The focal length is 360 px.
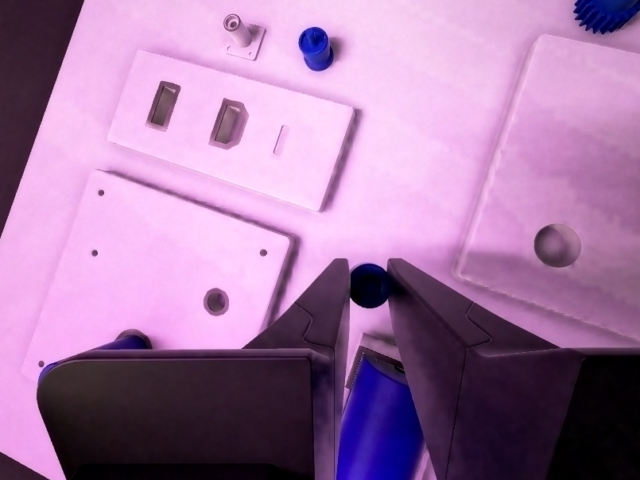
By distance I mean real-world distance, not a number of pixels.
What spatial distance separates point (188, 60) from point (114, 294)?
0.124m

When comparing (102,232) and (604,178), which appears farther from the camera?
(102,232)

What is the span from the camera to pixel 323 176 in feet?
0.533

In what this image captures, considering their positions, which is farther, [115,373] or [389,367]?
[389,367]

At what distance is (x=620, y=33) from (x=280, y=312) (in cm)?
19.3

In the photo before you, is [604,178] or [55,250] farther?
[55,250]

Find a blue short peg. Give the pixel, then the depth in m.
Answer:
[311, 44], 0.158 m

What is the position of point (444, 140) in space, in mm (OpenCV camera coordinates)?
(56, -46, 161)

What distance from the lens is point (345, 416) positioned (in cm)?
14.8

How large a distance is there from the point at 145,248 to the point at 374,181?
11.4 centimetres

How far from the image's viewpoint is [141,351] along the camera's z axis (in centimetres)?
3.9

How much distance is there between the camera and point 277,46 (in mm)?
176

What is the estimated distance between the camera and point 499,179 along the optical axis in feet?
0.472

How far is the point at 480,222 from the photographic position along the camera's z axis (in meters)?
0.145

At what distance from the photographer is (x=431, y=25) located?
16.2 centimetres

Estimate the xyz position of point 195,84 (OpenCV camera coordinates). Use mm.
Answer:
(-61, -76, 175)

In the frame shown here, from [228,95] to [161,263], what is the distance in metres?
0.086

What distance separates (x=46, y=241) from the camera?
20.0 cm
